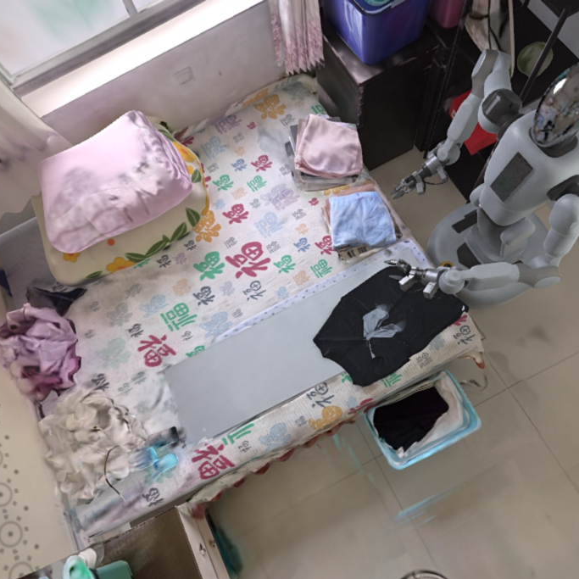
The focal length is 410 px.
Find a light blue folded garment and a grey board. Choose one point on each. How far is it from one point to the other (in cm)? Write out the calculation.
Light blue folded garment: pixel (353, 225), depth ~ 199.4 cm
Grey board: pixel (209, 376), depth ~ 200.1 cm
Offset in the image plane ~ 101.2 cm
Depth offset = 200.1 - 199.4 = 0.7 cm
Total distance = sqrt(offset in the image plane**2 + depth offset**2) = sqrt(101.2**2 + 0.7**2) = 101.2 cm
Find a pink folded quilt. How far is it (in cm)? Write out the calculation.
Pixel: (128, 161)
Edge pixels: (45, 219), (174, 146)
Size in pixels = sqrt((174 - 45)**2 + (219 - 146)**2) = 148 px
Real size ~ 69.2 cm
Distance = focal length * real size / size in pixels = 410 * 69.2 / 148 = 191.7 cm
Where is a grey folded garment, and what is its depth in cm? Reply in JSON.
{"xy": [296, 174], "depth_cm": 219.9}
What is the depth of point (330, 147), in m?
2.067
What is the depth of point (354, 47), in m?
1.920
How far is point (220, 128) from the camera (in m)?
2.364
